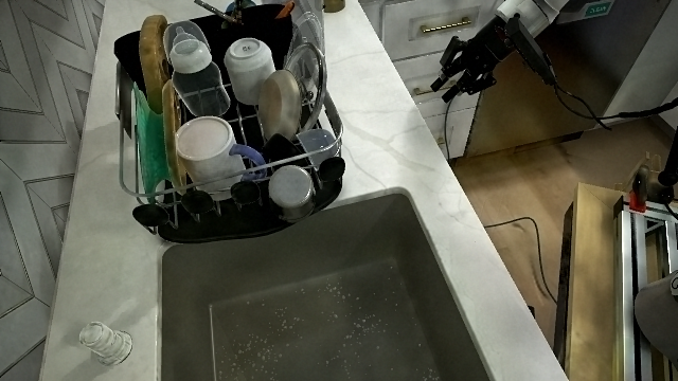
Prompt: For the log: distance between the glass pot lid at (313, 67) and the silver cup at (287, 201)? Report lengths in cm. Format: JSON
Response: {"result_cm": 22.4}

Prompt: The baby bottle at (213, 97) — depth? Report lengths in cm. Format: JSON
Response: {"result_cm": 70.4}

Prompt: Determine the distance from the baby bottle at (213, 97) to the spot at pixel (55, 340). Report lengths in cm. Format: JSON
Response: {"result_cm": 41.8}

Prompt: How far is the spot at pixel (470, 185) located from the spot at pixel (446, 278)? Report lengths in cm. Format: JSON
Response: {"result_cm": 132.4}

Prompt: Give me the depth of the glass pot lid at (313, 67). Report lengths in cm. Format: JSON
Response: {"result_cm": 63.6}

